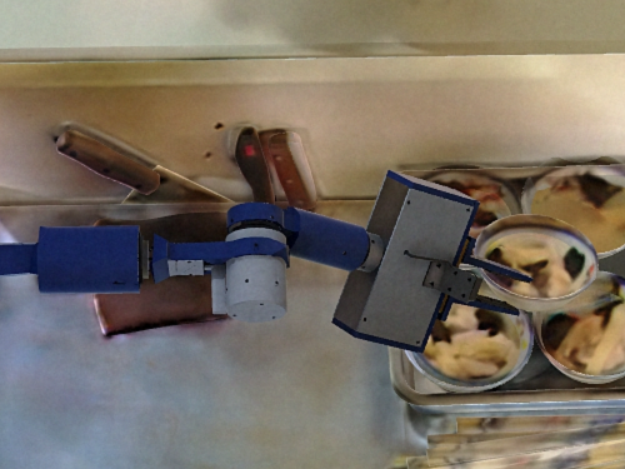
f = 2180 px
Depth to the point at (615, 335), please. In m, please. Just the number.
2.2

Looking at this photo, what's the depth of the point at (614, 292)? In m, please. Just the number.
2.2

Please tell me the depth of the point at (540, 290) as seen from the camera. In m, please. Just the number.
2.1

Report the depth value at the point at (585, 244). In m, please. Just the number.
2.2

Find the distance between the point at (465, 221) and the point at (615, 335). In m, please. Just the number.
0.2

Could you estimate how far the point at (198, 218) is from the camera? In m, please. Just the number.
2.3

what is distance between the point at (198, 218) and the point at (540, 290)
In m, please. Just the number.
0.4

